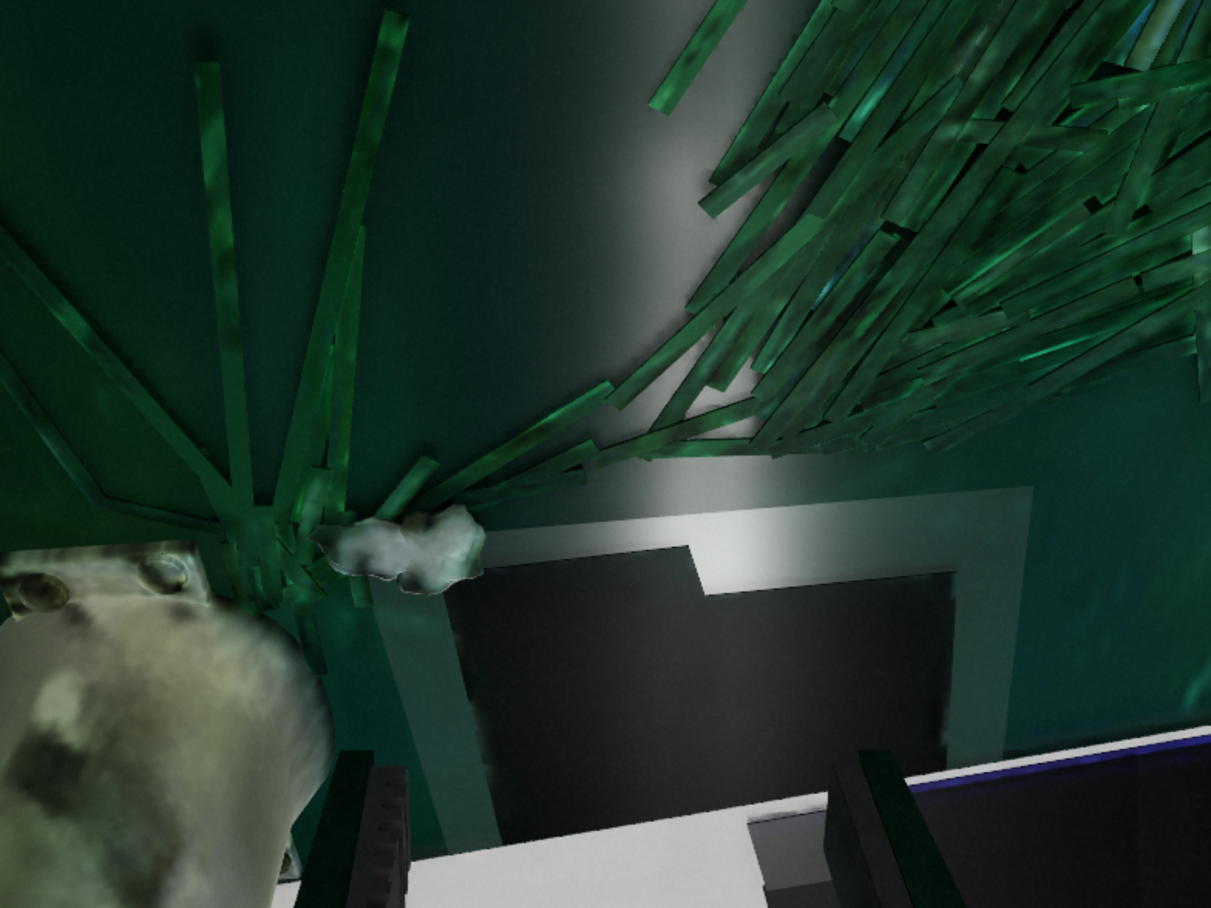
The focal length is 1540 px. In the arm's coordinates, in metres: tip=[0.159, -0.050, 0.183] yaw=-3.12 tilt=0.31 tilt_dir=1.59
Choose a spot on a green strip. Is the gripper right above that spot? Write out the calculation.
Green strip: pixel (890, 107)
Going straight down, the gripper lands at: (587, 270)
Error right in the image ≈ 0.044 m
Error up in the image ≈ 0.030 m
Image right, in the arm's axes = (cos(yaw), sin(yaw)) = (cos(-3.12), sin(-3.12)) = (-1.000, -0.022)
Image up, in the arm's axes = (-sin(yaw), cos(yaw)) = (0.022, -1.000)
Move = error right × image right + error up × image up = 0.044 × (-1.000, -0.022) + 0.030 × (0.022, -1.000) = (-0.043, -0.031) m
Target = tip + move = (0.159, -0.050) + (-0.043, -0.031) = (0.116, -0.081) m
Length of the move = √((-0.043)² + (-0.031)²) = 0.053 m
Lined up (within 0.02 m)? 0.053 ≥ 0.02, so no
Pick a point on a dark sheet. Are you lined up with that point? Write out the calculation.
Dark sheet: pixel (527, 748)
Going straight down, the gripper lands at: (587, 270)
Error right in the image ≈ -0.009 m
Error up in the image ≈ -0.114 m
Image right, in the arm's axes = (cos(yaw), sin(yaw)) = (cos(-3.12), sin(-3.12)) = (-1.000, -0.022)
Image up, in the arm's axes = (-sin(yaw), cos(yaw)) = (0.022, -1.000)
Move = error right × image right + error up × image up = -0.009 × (-1.000, -0.022) + (-0.114) × (0.022, -1.000) = (0.006, 0.114) m
Target = tip + move = (0.159, -0.050) + (0.006, 0.114) = (0.165, 0.064) m
Length of the move = √(0.006² + 0.114²) = 0.114 m
Lined up (within 0.02 m)? 0.114 ≥ 0.02, so no
